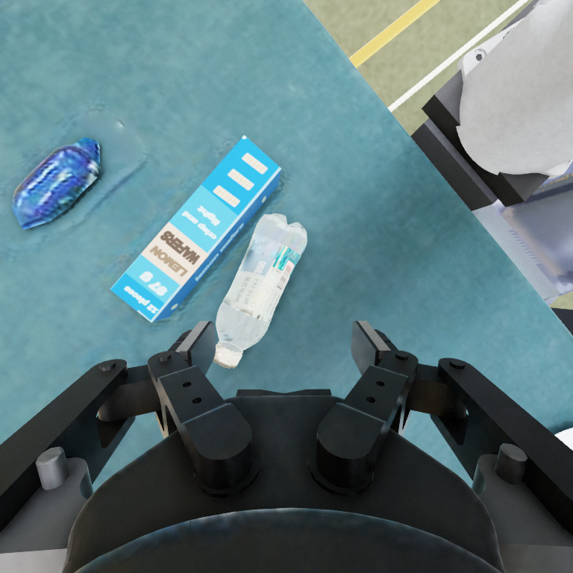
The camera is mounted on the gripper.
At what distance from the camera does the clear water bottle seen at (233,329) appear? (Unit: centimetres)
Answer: 26.5 cm
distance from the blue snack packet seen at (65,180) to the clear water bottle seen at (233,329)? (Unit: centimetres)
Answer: 24.0 cm
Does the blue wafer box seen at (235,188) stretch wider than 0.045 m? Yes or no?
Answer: yes
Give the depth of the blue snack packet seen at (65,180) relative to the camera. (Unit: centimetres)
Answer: 27.9 cm
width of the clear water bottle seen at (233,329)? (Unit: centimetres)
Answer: 5.3 cm
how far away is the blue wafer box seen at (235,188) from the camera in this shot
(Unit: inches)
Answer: 10.6 in
